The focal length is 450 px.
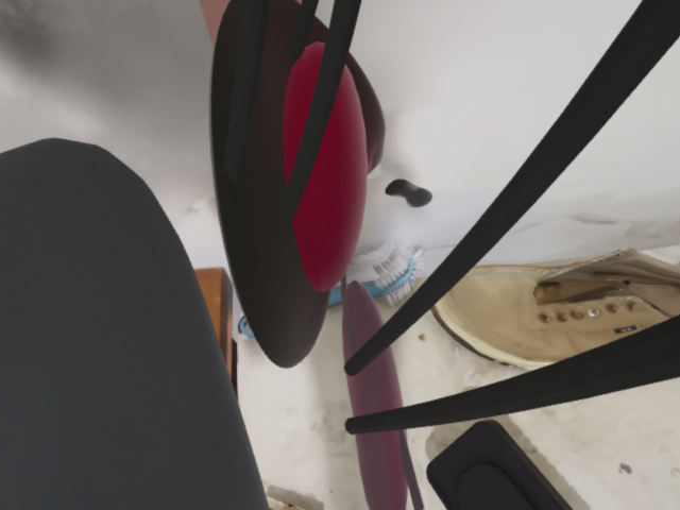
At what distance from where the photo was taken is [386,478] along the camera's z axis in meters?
0.17

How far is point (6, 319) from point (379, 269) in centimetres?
42.6

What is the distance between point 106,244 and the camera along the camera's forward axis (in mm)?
127

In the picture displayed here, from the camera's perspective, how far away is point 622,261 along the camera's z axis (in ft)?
1.46

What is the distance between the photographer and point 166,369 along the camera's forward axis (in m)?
0.11

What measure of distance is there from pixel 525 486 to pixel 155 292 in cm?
32.4

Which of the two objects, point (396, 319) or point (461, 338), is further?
point (461, 338)

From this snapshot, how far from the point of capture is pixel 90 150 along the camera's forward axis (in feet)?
0.53

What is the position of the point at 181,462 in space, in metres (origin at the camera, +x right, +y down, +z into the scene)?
(-0.037, 0.048, 0.102)

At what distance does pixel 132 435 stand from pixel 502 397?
8.1cm

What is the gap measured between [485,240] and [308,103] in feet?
0.37

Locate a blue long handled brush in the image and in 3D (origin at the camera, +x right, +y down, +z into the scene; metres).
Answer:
[407, 273], at (0.078, 0.021, 0.528)

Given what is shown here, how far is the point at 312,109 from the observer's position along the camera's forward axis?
134 mm

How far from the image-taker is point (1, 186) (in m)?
0.13

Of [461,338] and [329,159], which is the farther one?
[461,338]

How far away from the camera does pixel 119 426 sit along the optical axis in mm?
99

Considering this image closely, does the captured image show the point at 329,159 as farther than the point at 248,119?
Yes

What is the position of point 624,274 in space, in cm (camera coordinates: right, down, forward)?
(28.1, 1.9, 46.5)
